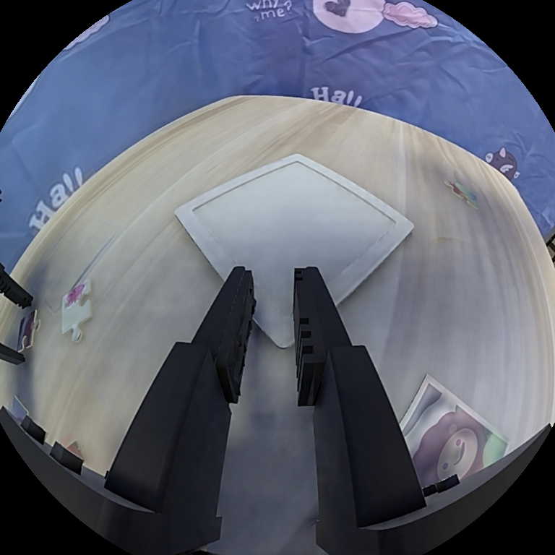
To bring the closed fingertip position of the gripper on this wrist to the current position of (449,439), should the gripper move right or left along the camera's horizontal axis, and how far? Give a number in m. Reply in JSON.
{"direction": "right", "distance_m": 0.077}

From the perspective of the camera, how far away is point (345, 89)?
27.7 centimetres

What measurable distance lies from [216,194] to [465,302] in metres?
0.17

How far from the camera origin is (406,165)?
0.17 m

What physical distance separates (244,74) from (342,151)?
355 mm

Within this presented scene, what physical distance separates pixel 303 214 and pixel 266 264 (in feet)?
0.13

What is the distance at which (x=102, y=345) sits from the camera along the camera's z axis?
8.2cm

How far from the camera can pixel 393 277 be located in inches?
3.92

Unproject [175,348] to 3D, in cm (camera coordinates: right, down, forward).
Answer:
(-1.6, 1.1, 3.0)

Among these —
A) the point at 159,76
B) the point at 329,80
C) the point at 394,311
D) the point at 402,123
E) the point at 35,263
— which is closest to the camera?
the point at 394,311

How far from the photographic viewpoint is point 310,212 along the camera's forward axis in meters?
0.12

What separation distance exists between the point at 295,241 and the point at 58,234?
0.763 ft

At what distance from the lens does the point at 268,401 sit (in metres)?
0.07

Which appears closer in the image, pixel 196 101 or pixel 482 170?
pixel 482 170

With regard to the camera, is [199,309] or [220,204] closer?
[199,309]

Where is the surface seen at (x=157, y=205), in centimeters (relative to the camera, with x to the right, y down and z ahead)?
(-8.8, -5.3, 13.7)

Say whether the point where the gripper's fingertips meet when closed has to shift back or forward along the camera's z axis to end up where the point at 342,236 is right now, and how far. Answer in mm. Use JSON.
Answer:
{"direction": "forward", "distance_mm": 40}

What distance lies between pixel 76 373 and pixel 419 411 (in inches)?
6.64

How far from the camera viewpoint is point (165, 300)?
3.77 inches

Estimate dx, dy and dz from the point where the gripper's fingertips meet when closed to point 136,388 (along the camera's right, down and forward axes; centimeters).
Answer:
(-6.2, 4.5, 0.3)

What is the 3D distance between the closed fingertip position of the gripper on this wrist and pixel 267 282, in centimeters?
2.7

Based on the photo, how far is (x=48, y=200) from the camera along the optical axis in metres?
0.15

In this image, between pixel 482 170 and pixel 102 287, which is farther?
pixel 482 170

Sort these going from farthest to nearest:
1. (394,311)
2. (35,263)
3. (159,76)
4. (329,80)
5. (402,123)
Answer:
(329,80)
(402,123)
(159,76)
(35,263)
(394,311)

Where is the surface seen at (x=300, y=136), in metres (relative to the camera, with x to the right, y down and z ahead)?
(0.024, -0.146, 0.191)

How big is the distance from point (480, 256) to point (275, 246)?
0.15m

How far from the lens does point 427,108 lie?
235 mm
